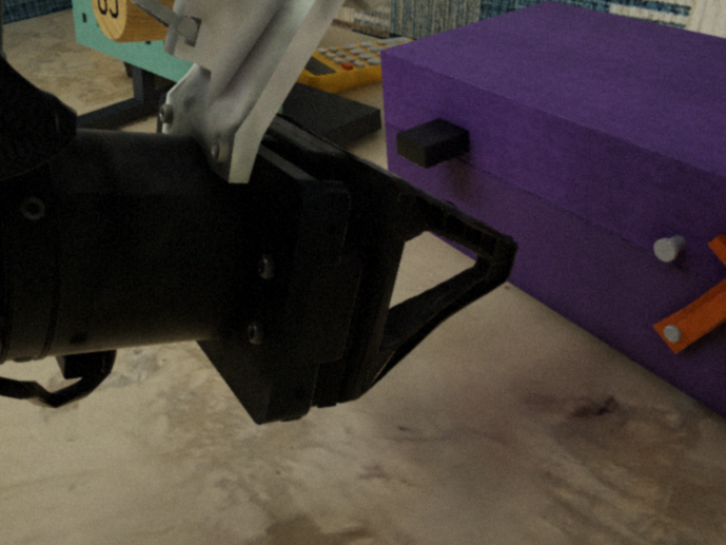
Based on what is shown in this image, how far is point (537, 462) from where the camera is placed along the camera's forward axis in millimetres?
267

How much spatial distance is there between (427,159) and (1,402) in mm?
230

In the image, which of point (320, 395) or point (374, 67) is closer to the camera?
point (320, 395)

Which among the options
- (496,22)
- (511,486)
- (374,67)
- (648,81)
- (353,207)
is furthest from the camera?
(374,67)

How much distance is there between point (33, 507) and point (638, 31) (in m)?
0.368

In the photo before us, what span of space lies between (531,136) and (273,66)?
172 millimetres

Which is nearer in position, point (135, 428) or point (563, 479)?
point (563, 479)

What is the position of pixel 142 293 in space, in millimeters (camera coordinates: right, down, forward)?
(-52, 5, 163)

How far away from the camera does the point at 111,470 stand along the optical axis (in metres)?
0.280

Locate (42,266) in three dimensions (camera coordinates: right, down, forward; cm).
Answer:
(-6.9, -0.1, 14.9)

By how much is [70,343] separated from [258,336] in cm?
4.5

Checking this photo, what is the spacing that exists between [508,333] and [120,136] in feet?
0.704

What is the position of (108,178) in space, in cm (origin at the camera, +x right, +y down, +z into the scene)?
(-5.9, -2.2, 15.9)

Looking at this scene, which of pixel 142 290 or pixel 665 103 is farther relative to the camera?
pixel 665 103

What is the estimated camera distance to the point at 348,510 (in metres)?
0.256

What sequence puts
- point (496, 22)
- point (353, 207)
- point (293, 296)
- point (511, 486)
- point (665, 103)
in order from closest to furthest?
1. point (293, 296)
2. point (353, 207)
3. point (511, 486)
4. point (665, 103)
5. point (496, 22)

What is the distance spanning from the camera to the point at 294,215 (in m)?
0.154

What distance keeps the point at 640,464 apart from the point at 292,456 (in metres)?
0.135

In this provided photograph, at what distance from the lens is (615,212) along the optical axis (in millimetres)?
283

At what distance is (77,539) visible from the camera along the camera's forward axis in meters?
0.255

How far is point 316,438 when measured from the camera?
0.286 meters

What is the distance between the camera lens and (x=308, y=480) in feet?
0.881

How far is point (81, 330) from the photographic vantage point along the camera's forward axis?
0.531 feet
